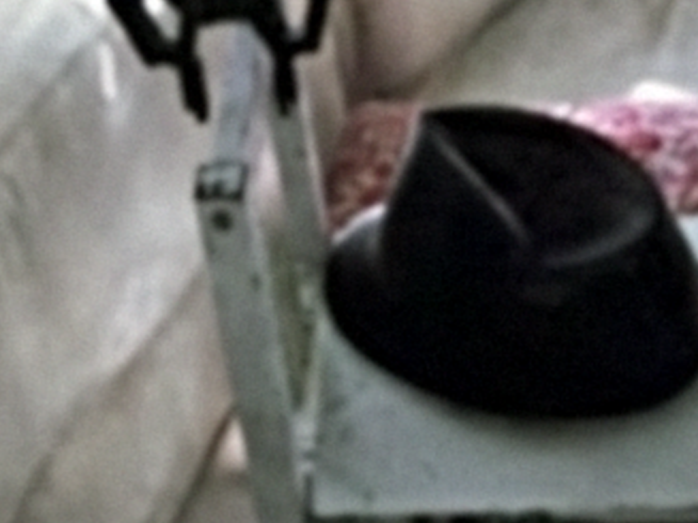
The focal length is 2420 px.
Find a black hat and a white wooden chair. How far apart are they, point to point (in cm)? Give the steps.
Black hat: pixel (581, 284), depth ≈ 145.0 cm
White wooden chair: pixel (312, 460), depth ≈ 148.3 cm
Offset across the image ≈ 19.3 cm
Depth offset = 148.3 − 145.0 = 3.3 cm
Total distance = √(offset across the image² + depth offset²) = √(19.3² + 3.3²) = 19.6 cm
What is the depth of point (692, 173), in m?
1.979
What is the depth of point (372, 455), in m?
1.477
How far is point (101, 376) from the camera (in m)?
1.735
